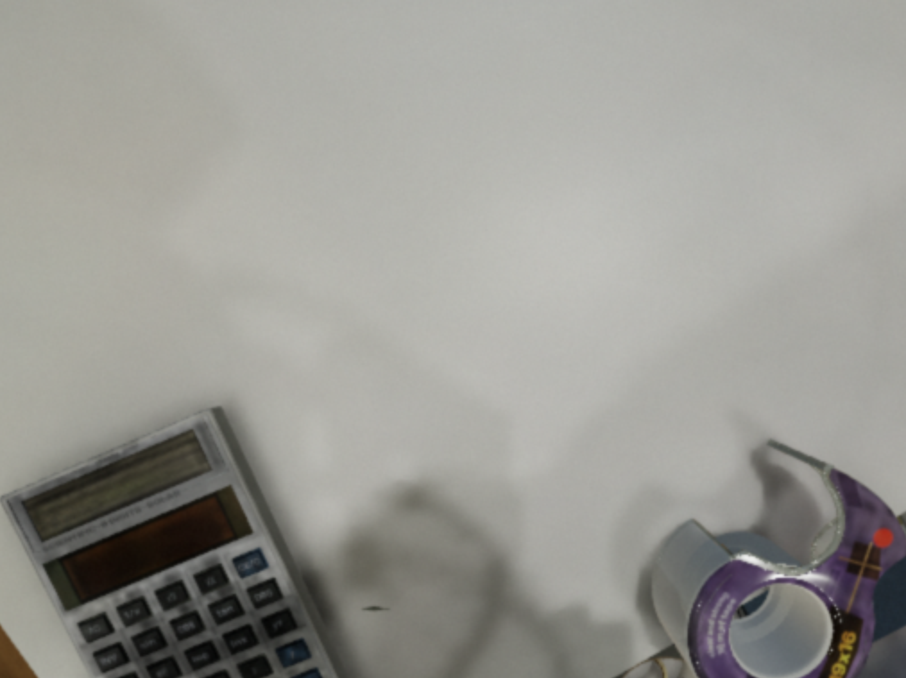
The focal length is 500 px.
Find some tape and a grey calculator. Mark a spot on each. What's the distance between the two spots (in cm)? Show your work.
Tape: at (817, 628), depth ~ 14.3 cm
Grey calculator: at (144, 553), depth ~ 15.2 cm
Offset across the image ~ 19.9 cm
Depth offset = 15.2 - 14.3 = 0.9 cm
Straight-line distance = sqrt(offset across the image**2 + depth offset**2) = sqrt(19.9**2 + 0.9**2) = 19.9 cm
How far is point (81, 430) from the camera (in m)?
0.159
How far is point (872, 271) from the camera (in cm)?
15.6
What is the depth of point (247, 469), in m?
0.156
